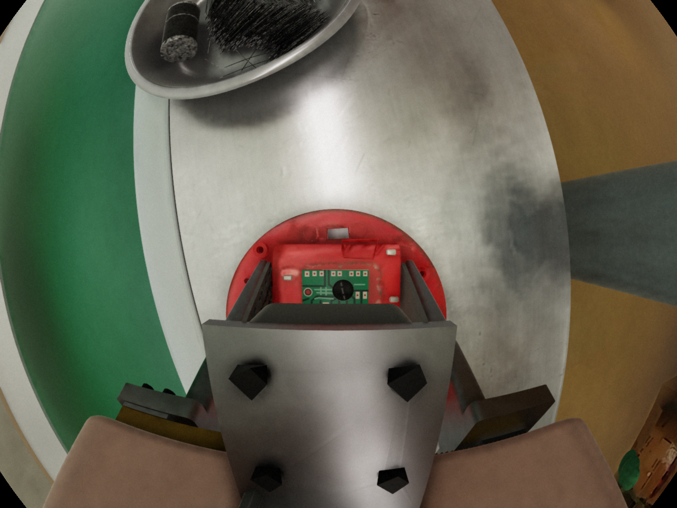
For this photo, is the point at (340, 300) or the point at (552, 156) closer to the camera?
(A) the point at (552, 156)
(B) the point at (340, 300)
B
What's the z-distance of the black cylinder seen at (186, 32) from the camera?
(A) 8.9 cm
(B) 14.0 cm
B
delta depth the point at (91, 403) vs the dark wire handful seen at (259, 21)?
(A) 9.1 cm
(B) 3.0 cm
(C) 1.7 cm
(D) 5.2 cm
D
